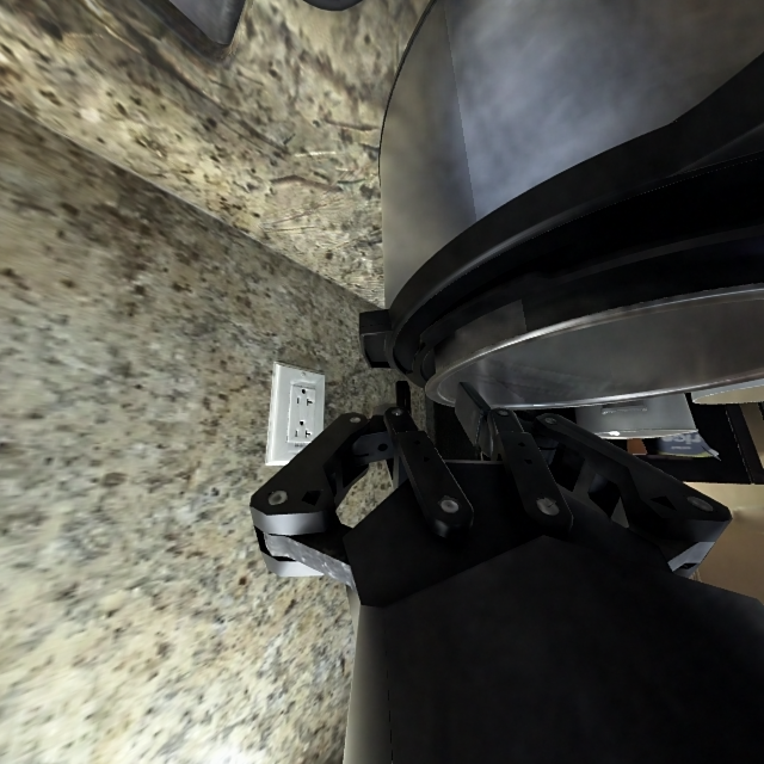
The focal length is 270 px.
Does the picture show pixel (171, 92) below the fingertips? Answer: no
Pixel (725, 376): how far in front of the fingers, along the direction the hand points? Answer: approx. 0.7cm
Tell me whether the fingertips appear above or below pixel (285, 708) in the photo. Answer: above
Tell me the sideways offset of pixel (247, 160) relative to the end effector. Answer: 15.1cm to the left
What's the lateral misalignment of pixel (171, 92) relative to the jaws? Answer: 18.4cm to the left
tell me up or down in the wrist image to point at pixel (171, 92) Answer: up
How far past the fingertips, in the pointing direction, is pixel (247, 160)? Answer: approx. 14.6cm
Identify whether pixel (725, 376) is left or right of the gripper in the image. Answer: right
